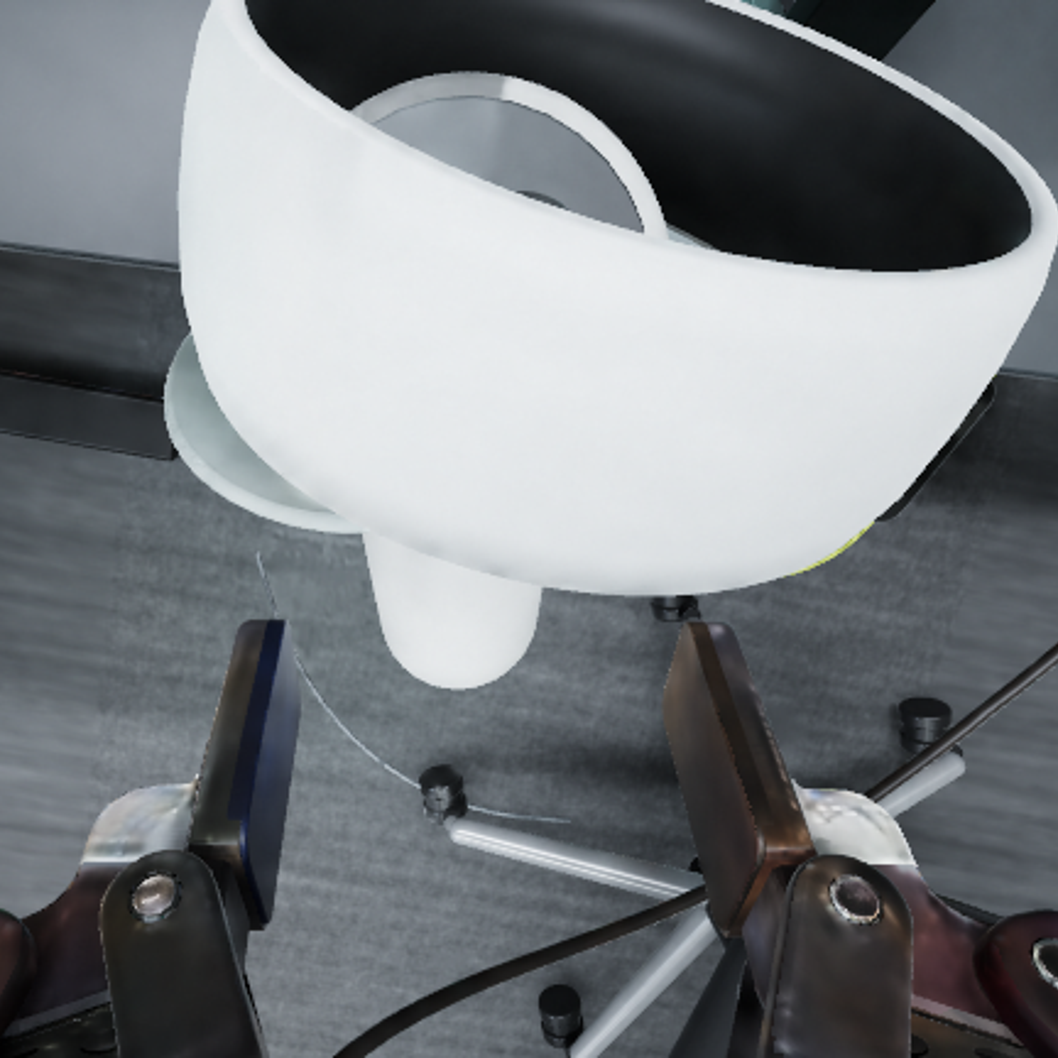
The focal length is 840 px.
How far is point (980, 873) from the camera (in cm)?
108.9
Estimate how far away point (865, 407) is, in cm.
6.2
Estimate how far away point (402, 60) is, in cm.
11.1
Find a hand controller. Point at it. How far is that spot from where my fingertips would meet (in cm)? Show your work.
Where the fingertips would meet: at (485, 636), depth ≈ 13.3 cm
Hand controller: at (858, 243), depth ≈ 10.9 cm
Ahead = object depth − fingertip depth = 10.9 − 13.3 = -2.4 cm
Right of the fingertips ≈ 4.7 cm
Down from the fingertips ≈ -5.4 cm
Total distance = √(ahead² + right² + down²) = √((-2.4)² + 4.7² + (-5.4)²) = 7.6 cm
